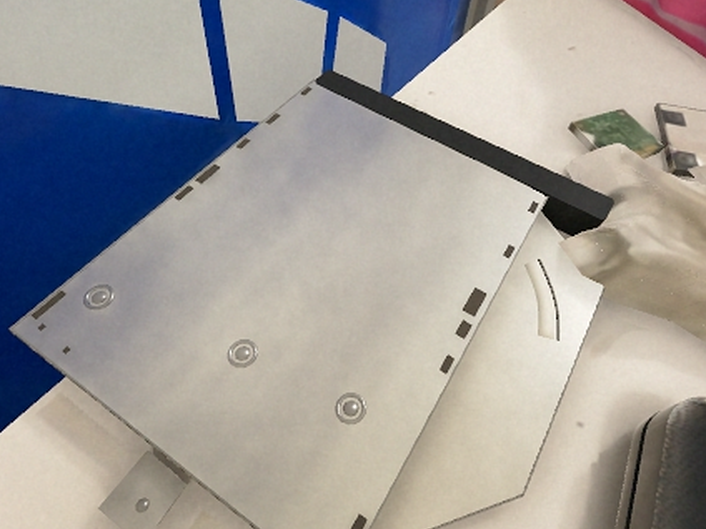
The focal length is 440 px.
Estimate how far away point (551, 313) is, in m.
0.130
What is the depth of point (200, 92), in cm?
15.7
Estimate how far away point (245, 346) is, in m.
0.111
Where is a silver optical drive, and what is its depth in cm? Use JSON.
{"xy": [238, 321], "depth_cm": 11.5}
